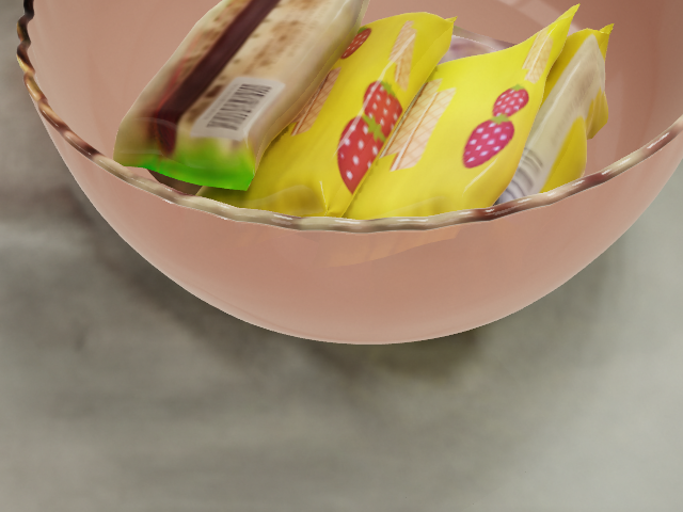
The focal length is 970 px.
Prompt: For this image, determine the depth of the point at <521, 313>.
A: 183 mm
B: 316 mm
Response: B

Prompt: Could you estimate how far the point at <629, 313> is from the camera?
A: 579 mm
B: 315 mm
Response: B

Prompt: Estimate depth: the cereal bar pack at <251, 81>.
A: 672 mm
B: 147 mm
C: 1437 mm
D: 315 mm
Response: D

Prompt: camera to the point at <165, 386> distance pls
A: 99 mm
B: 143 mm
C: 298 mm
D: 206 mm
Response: C

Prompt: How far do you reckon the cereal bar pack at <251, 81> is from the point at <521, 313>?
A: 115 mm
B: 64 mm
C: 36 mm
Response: A

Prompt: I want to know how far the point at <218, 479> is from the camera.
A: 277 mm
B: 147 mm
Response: A

